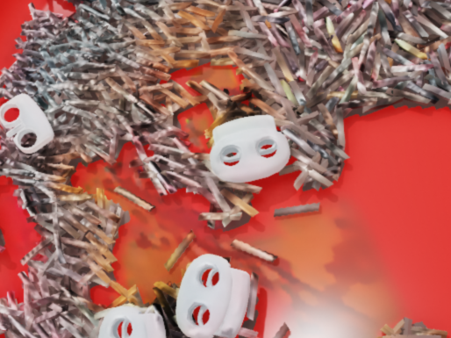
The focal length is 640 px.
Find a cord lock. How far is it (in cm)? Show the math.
Position in the image: (225, 321)
Endpoints: (179, 290), (246, 307)
Apparent size = √((246 − 179)² + (307 − 290)²) = 69 px
Physical size ≈ 1.8 cm
Distance from the camera = focal length × physical size / apparent size = 640 × 1.8 / 69 = 16.7 cm
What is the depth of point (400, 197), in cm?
17.4
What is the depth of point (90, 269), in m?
0.181
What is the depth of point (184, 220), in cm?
18.2
